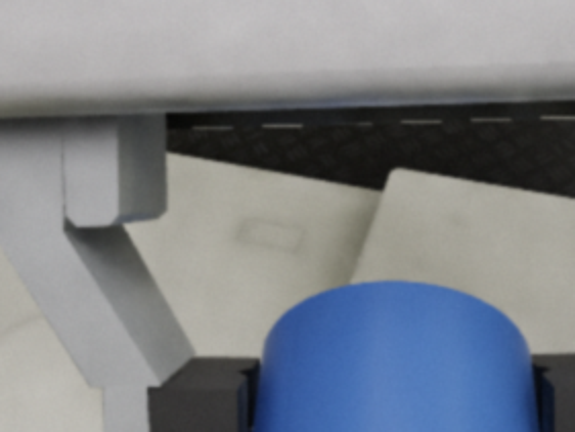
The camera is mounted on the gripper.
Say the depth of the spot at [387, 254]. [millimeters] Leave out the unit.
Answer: 225
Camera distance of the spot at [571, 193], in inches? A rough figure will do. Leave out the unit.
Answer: 10
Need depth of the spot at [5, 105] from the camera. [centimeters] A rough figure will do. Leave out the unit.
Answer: 9
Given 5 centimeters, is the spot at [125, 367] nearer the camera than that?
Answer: no
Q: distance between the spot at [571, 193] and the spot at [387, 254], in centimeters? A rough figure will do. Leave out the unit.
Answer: 7
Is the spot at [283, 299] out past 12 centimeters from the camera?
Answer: yes
